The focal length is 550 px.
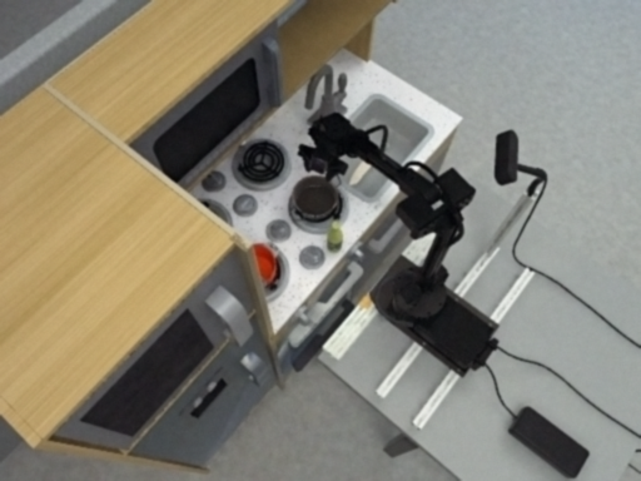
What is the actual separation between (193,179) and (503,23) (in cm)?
181.6

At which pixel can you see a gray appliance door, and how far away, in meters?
[185, 427], 1.027 meters

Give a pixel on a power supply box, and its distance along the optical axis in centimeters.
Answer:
[562, 455], 96.8 centimeters

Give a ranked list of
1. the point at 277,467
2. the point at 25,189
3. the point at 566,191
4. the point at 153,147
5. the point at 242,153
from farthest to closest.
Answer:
1. the point at 566,191
2. the point at 277,467
3. the point at 242,153
4. the point at 153,147
5. the point at 25,189

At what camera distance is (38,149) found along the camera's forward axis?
28.53 inches

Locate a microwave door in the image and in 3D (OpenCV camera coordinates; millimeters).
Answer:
(192, 128), at (-201, -175, 856)

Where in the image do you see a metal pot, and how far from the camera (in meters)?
[312,189], 1.198 meters

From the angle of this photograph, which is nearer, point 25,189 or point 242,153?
point 25,189

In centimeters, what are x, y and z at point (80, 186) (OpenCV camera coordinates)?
(-30.8, -7.0, 70.3)

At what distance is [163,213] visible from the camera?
0.688m

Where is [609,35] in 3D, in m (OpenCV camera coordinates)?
(1.177, -0.835, 2.234)

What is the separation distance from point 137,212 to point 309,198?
544 millimetres

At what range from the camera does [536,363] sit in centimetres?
105.3

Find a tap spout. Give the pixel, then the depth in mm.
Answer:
(328, 69), 1128 mm

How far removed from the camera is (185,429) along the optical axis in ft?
3.387

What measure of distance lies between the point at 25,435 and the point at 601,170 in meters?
1.967

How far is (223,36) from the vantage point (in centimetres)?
81.1

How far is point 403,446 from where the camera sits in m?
1.282

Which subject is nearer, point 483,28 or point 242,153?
point 242,153

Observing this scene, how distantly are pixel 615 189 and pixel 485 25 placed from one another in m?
0.851

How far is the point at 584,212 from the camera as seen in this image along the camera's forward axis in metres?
1.894

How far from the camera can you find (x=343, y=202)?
1.201m
